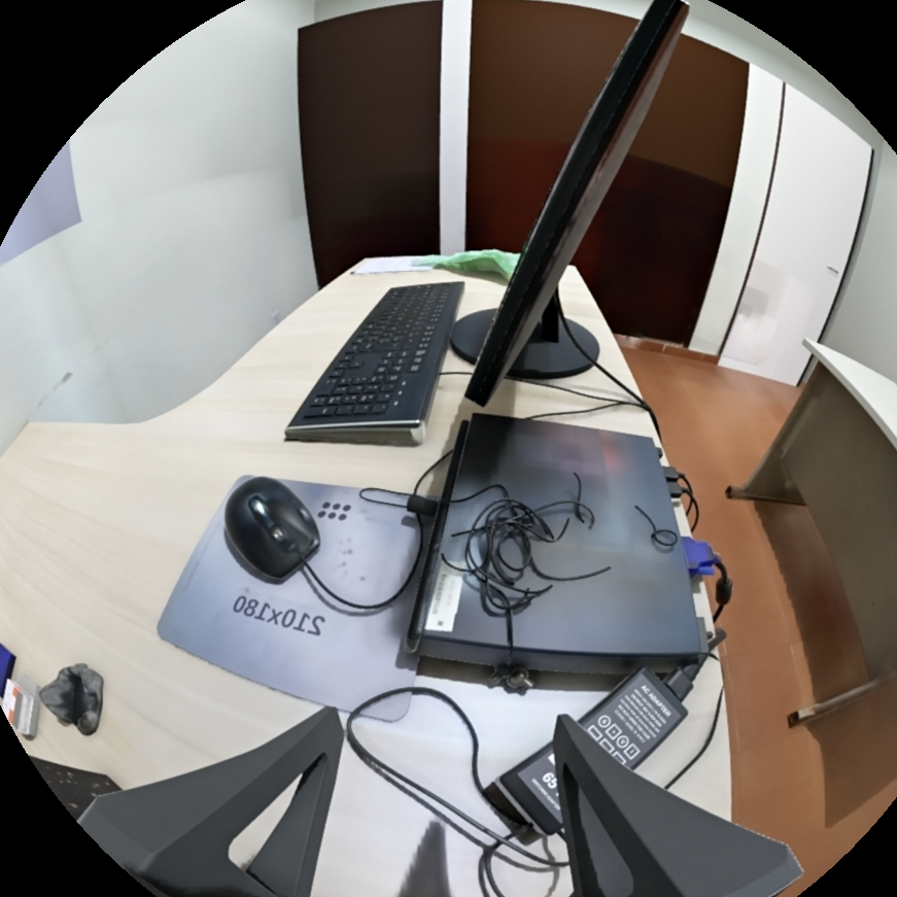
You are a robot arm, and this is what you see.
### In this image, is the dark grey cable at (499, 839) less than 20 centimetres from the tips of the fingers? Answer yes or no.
yes

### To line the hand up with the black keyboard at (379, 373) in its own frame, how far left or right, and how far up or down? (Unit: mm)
103 millimetres to the left, 138 millimetres up

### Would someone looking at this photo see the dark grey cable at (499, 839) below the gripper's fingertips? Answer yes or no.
yes

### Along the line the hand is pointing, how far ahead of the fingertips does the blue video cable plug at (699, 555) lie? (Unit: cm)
14.6 centimetres

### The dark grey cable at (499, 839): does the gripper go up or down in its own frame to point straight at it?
down

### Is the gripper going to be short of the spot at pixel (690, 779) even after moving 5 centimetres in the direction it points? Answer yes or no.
no

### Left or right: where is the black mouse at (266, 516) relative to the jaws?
left

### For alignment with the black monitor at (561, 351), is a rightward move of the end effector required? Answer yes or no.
yes

